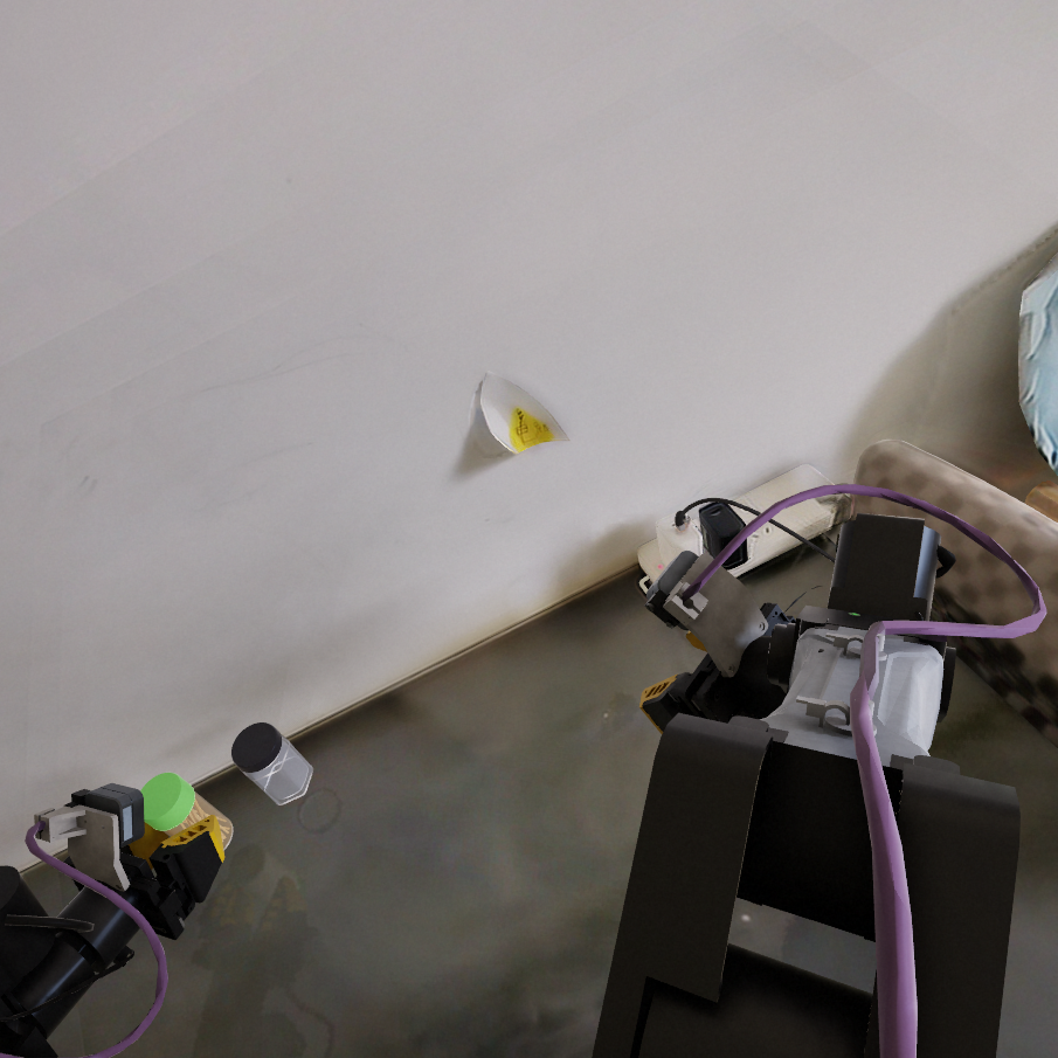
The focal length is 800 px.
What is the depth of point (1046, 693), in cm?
69.9
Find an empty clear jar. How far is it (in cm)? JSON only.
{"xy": [287, 773], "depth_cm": 77.0}
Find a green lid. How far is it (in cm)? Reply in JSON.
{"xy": [165, 807], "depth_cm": 68.5}
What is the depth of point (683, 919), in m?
0.220
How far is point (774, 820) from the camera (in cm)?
24.7
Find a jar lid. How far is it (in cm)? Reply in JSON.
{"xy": [255, 746], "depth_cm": 76.0}
